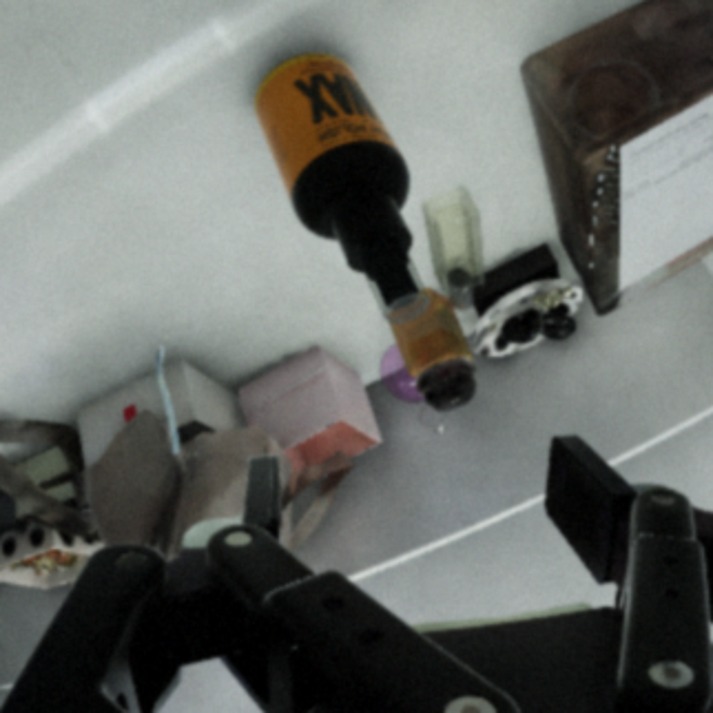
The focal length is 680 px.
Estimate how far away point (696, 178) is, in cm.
33.3
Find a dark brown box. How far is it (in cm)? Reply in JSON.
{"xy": [634, 78], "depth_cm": 28.6}
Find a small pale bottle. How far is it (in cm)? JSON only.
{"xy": [463, 246], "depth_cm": 41.2}
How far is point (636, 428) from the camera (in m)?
0.488
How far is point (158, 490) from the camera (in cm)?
39.6
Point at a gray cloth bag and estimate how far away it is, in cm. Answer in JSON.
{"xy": [129, 494], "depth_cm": 40.0}
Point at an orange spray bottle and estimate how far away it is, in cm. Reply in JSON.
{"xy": [304, 127], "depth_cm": 25.8}
